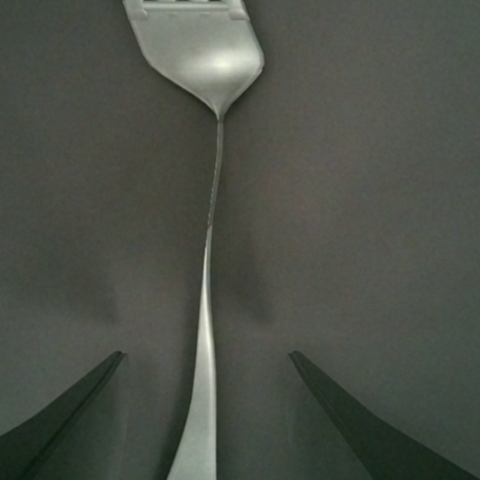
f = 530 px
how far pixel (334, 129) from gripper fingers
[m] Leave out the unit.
0.056
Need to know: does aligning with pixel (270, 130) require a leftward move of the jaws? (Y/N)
N
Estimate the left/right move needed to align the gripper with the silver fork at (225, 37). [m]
right: 0.004
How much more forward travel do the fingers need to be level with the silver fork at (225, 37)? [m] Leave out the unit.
0.033
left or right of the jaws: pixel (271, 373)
right
